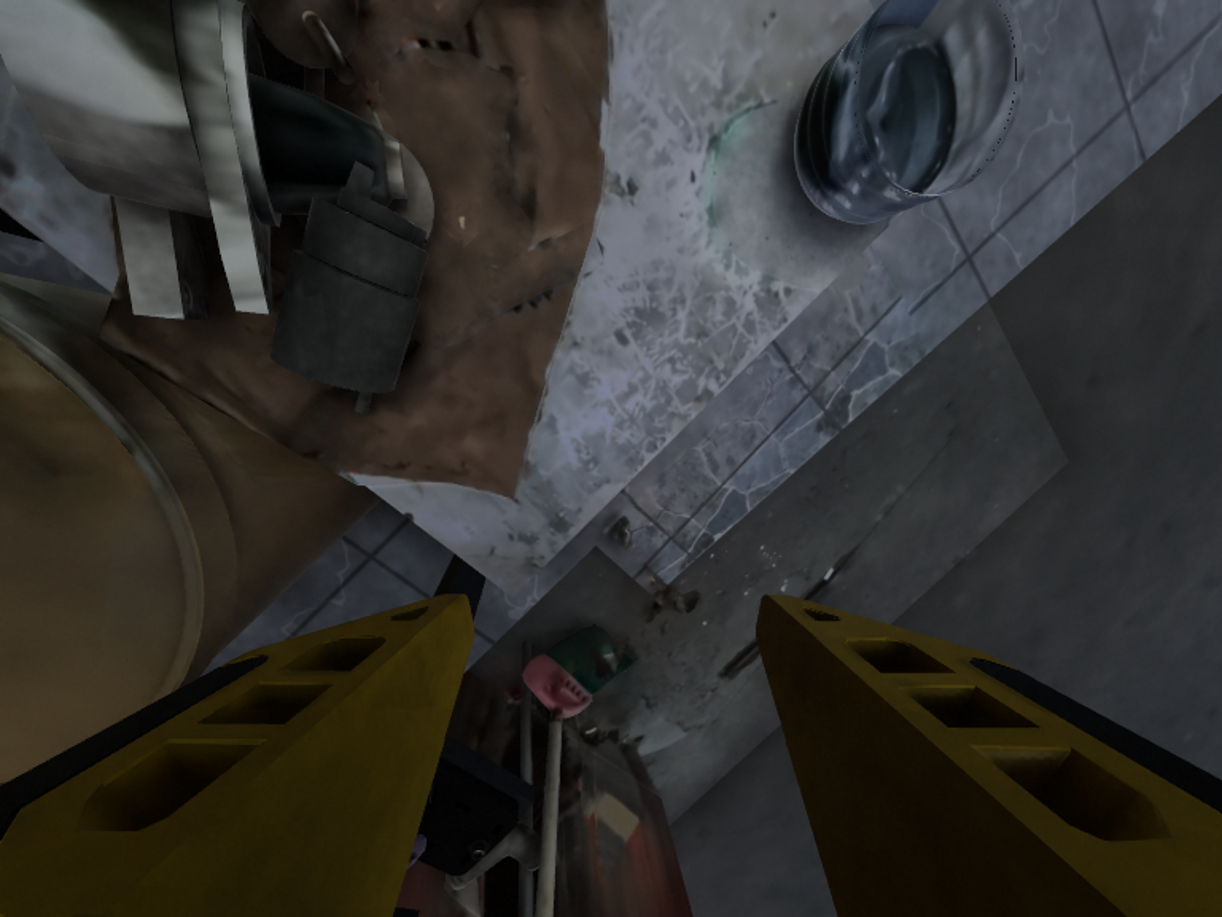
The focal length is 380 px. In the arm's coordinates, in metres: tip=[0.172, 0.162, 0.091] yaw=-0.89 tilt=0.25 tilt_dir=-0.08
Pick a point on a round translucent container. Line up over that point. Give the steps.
Round translucent container: at (872, 94)
Going straight down, the gripper lands at: (571, 458)
Offset right in the image ≈ 0.162 m
Offset up in the image ≈ 0.197 m
Image right, in the arm's axes = (cos(yaw), sin(yaw)) = (cos(-0.89), sin(-0.89)) = (0.629, -0.777)
Image up, in the arm's axes = (-sin(yaw), cos(yaw)) = (0.777, 0.629)
Move = offset right × image right + offset up × image up = 0.162 × (0.629, -0.777) + 0.197 × (0.777, 0.629) = (0.255, -0.002) m
Goal = tip + move = (0.172, 0.162) + (0.255, -0.002) = (0.427, 0.160) m
Length of the move = √(0.255² + (-0.002)²) = 0.255 m
Lined up before moving (within 0.02 m)? 0.255 ≥ 0.02, so no
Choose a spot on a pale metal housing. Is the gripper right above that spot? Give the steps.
Pale metal housing: at (209, 105)
Going straight down, the gripper lands at: (571, 458)
Offset right in the image ≈ -0.118 m
Offset up in the image ≈ 0.139 m
Image right, in the arm's axes = (cos(yaw), sin(yaw)) = (cos(-0.89), sin(-0.89)) = (0.629, -0.777)
Image up, in the arm's axes = (-sin(yaw), cos(yaw)) = (0.777, 0.629)
Move = offset right × image right + offset up × image up = -0.118 × (0.629, -0.777) + 0.139 × (0.777, 0.629) = (0.034, 0.179) m
Goal = tip + move = (0.172, 0.162) + (0.034, 0.179) = (0.206, 0.341) m
Length of the move = √(0.034² + 0.179²) = 0.182 m
Lined up (within 0.02 m)? 0.182 ≥ 0.02, so no
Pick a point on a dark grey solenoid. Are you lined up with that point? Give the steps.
Dark grey solenoid: at (346, 346)
Going straight down, the gripper lands at: (571, 458)
Offset right in the image ≈ -0.101 m
Offset up in the image ≈ 0.066 m
Image right, in the arm's axes = (cos(yaw), sin(yaw)) = (cos(-0.89), sin(-0.89)) = (0.629, -0.777)
Image up, in the arm's axes = (-sin(yaw), cos(yaw)) = (0.777, 0.629)
Move = offset right × image right + offset up × image up = -0.101 × (0.629, -0.777) + 0.066 × (0.777, 0.629) = (-0.012, 0.120) m
Goal = tip + move = (0.172, 0.162) + (-0.012, 0.120) = (0.160, 0.282) m
Length of the move = √((-0.012)² + 0.120²) = 0.121 m
Lined up (within 0.02 m)? 0.121 ≥ 0.02, so no
